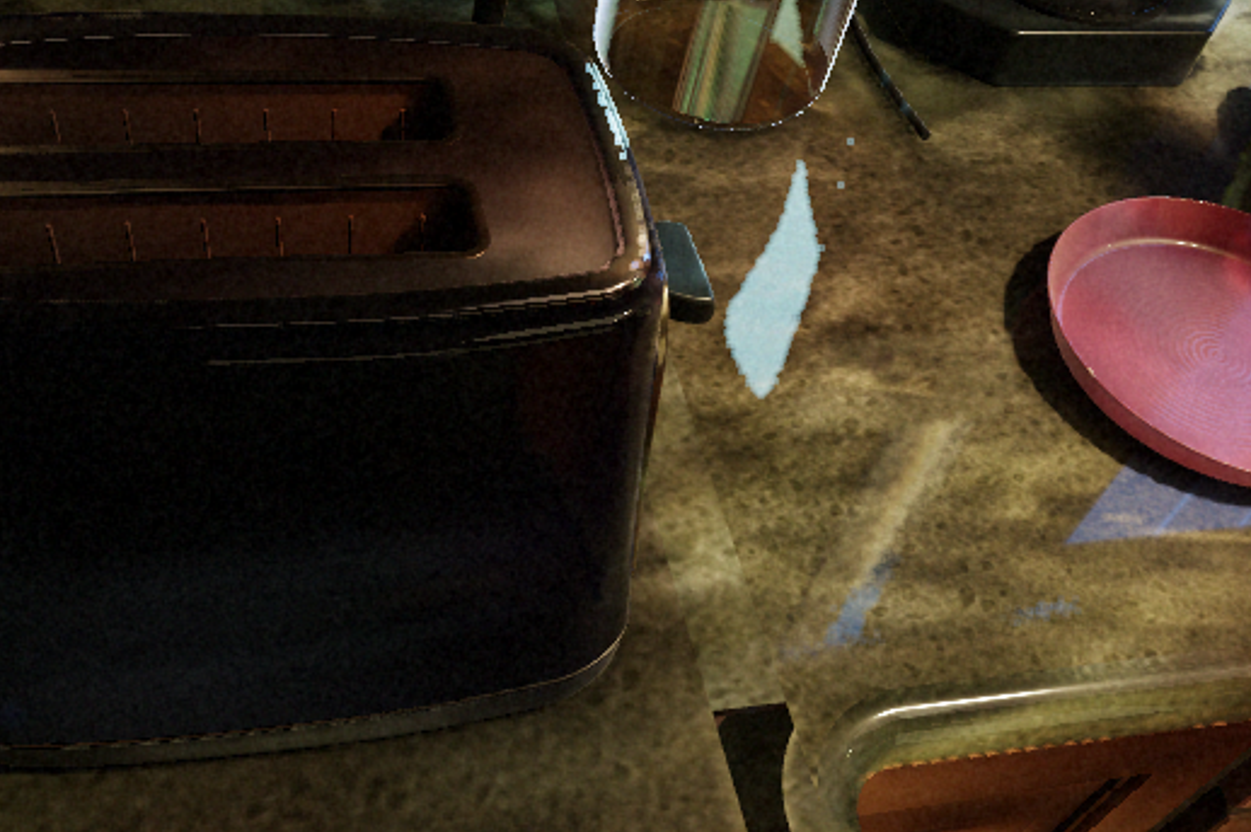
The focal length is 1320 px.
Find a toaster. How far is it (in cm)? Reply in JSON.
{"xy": [439, 267], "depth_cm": 35.6}
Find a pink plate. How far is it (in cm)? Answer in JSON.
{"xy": [1126, 276], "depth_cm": 67.7}
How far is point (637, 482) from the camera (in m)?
0.420
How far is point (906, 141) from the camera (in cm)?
72.6
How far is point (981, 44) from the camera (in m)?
0.752
